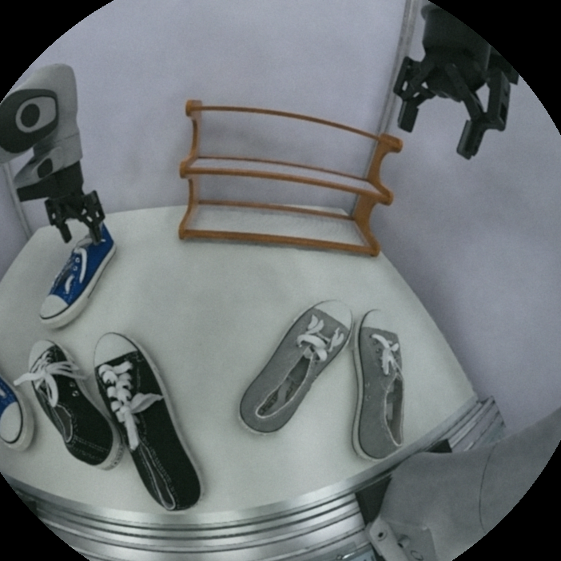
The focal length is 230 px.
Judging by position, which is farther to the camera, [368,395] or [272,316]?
[272,316]

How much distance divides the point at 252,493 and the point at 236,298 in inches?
11.98

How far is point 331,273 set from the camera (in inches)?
19.09

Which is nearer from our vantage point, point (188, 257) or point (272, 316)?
point (272, 316)

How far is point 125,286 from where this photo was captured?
35.7 cm

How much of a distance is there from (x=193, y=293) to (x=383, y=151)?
57.3cm

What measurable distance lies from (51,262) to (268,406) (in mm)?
599

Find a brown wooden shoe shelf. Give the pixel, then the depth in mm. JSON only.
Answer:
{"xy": [340, 228], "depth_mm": 606}

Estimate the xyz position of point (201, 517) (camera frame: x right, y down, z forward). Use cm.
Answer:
(-8.8, 27.5, 14.5)

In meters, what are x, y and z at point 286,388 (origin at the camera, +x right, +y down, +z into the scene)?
(0.009, 0.138, 0.265)

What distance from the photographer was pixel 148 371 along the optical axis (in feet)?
0.765

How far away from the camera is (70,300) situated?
26.8 centimetres

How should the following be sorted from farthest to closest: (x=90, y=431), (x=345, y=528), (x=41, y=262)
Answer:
(x=41, y=262), (x=345, y=528), (x=90, y=431)

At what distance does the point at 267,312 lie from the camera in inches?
14.85

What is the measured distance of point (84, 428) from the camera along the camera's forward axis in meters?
0.119

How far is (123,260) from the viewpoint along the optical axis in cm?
40.5

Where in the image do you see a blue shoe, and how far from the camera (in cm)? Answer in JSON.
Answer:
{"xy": [85, 280], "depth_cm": 30.6}

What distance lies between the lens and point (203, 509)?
148mm

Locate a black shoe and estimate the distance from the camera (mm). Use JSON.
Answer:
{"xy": [152, 455], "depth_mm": 146}

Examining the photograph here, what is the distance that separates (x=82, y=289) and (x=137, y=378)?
22.8cm
